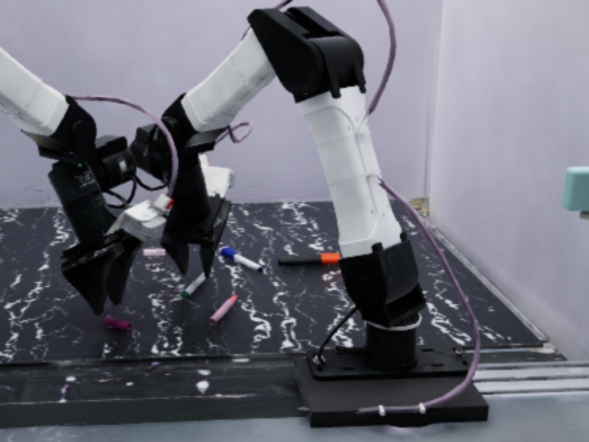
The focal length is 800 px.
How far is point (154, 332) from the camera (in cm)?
111.6
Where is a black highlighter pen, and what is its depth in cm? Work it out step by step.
Pixel: (298, 261)
Edge pixels: (278, 261), (322, 258)
Size in the image = √((322 - 278)² + (261 - 258)²) = 44 px
True size ≈ 7.6 cm
Distance from the camera = focal length · true size / size in the image = 800 · 7.6 / 44 = 138.2 cm
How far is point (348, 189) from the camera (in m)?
0.936
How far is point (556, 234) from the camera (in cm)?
115.8
